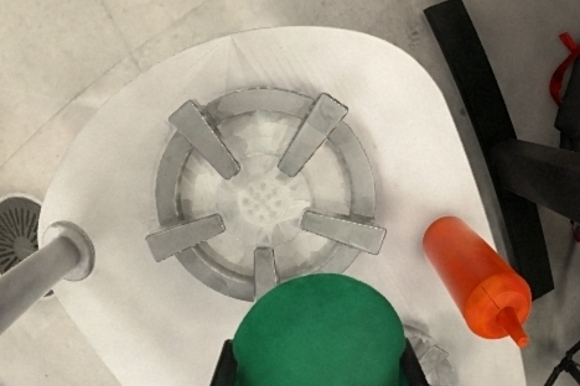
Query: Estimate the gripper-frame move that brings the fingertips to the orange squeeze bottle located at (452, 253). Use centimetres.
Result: right: 7.5 centimeters, up: 1.5 centimeters and forward: 6.8 centimeters
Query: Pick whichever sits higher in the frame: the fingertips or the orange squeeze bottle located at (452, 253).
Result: the orange squeeze bottle located at (452, 253)
